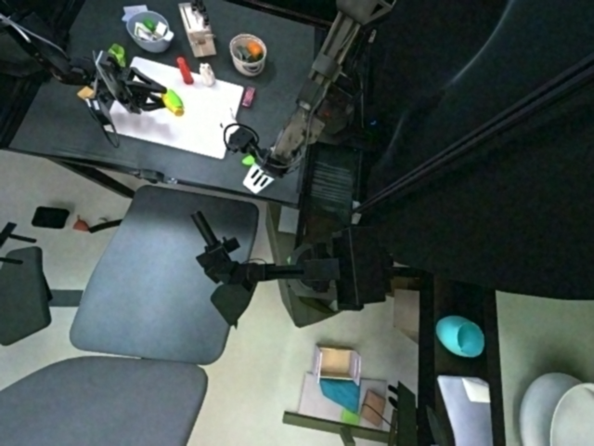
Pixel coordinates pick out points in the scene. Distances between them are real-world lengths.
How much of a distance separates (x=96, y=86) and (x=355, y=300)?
0.736m

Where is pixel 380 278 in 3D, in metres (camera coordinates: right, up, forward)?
(0.106, -0.070, 0.265)

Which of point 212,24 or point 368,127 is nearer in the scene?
point 368,127

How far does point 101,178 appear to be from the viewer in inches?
41.33

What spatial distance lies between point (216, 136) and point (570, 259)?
79.0 centimetres

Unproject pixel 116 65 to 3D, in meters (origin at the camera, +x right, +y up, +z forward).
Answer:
(-0.422, 0.367, 0.489)

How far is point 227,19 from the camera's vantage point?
0.775m

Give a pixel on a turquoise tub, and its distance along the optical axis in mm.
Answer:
[453,336], 589 mm

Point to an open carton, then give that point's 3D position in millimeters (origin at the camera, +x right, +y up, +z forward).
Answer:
[344, 357], at (301, -844, 1317)

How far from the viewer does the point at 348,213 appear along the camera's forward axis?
0.691 metres

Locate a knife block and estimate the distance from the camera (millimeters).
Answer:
(194,27), 620 millimeters

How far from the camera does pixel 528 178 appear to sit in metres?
0.264

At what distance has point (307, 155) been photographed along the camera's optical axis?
71.0cm

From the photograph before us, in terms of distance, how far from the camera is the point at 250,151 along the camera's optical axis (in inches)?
19.84

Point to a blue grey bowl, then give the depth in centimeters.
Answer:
(130,24), 65.7 centimeters

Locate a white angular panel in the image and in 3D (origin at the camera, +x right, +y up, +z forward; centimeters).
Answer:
[477,395], at (35.6, -33.9, 41.3)

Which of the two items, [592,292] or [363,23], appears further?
[363,23]

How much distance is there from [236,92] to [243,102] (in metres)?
0.051

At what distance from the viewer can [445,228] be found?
1.354ft

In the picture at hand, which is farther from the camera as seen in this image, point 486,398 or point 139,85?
point 139,85

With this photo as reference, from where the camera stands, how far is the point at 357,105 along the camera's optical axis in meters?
0.695

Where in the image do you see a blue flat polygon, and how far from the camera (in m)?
[340, 393], 1.192 m

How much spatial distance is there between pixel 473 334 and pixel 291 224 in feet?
2.225
